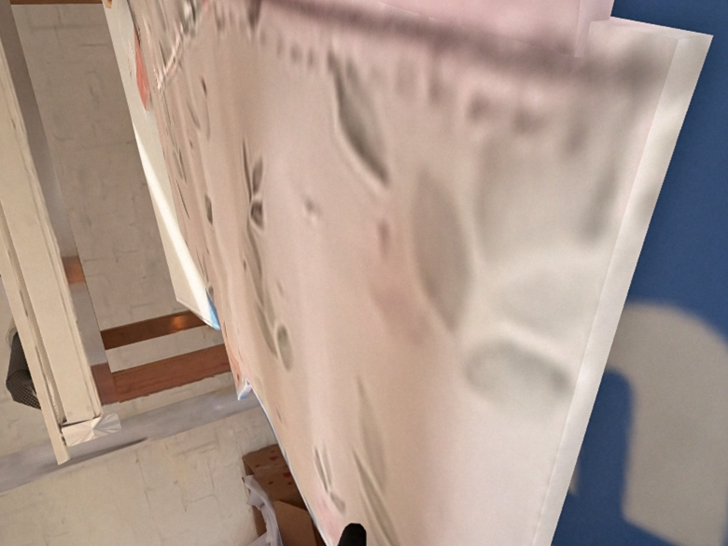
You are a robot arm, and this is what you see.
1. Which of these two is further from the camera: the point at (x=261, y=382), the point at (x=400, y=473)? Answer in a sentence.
Of the pair the point at (x=261, y=382) and the point at (x=400, y=473), the one farther out is the point at (x=261, y=382).
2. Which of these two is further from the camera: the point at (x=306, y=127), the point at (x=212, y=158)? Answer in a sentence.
Of the pair the point at (x=306, y=127) and the point at (x=212, y=158), the one farther out is the point at (x=212, y=158).
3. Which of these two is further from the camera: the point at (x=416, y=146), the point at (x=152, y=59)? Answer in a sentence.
Of the pair the point at (x=416, y=146) and the point at (x=152, y=59), the one farther out is the point at (x=152, y=59).
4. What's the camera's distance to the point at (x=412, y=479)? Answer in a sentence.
By my estimate, the point at (x=412, y=479) is 0.064 meters from the camera.
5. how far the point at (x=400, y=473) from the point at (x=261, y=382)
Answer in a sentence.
The segment joining the point at (x=400, y=473) and the point at (x=261, y=382) has a length of 0.082 meters.
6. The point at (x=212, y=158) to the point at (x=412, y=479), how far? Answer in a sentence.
The estimated distance from the point at (x=412, y=479) to the point at (x=212, y=158) is 0.088 meters.
